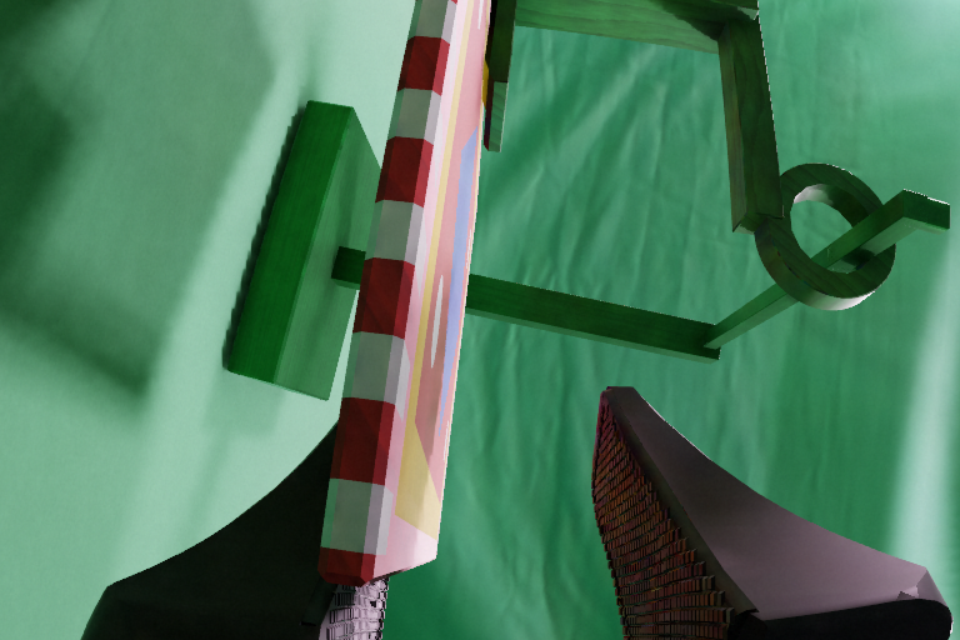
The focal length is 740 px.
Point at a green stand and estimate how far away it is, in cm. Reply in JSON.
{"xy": [298, 326], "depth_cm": 26.8}
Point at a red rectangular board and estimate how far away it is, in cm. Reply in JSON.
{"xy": [381, 420], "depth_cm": 5.2}
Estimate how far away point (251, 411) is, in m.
0.293
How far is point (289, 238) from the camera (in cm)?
26.6
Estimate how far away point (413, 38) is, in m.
0.064
